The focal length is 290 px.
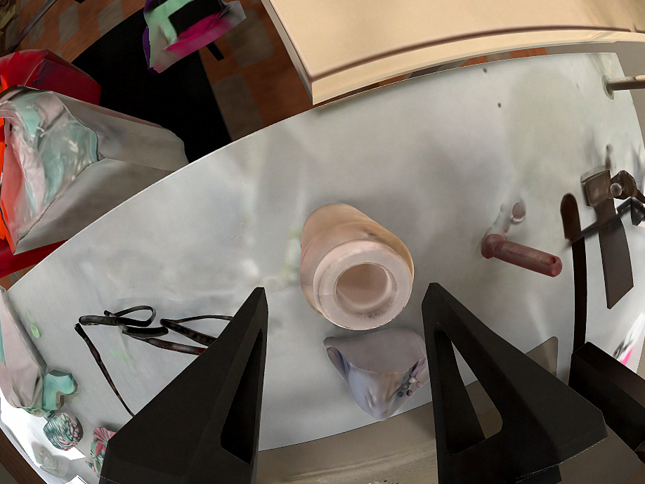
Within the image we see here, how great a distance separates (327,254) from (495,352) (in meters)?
0.054

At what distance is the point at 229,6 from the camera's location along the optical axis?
1.284 feet

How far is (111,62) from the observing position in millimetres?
432

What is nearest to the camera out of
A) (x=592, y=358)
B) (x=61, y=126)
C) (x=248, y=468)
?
(x=248, y=468)

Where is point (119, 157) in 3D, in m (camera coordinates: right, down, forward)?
(-0.234, -0.100, 0.273)

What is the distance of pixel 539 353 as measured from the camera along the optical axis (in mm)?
218

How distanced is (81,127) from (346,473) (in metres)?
0.478

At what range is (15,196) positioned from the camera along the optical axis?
0.239 m

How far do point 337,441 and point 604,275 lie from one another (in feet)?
1.054

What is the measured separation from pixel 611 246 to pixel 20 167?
72.5 centimetres

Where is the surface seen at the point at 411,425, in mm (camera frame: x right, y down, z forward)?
(83, 169, 227)

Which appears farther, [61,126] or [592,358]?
[61,126]

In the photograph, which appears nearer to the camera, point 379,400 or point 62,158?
point 379,400

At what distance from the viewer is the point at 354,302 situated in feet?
0.306

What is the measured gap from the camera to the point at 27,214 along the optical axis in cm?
23.3

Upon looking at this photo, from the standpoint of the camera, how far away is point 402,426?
22.7 cm

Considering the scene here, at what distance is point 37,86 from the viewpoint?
0.273 m
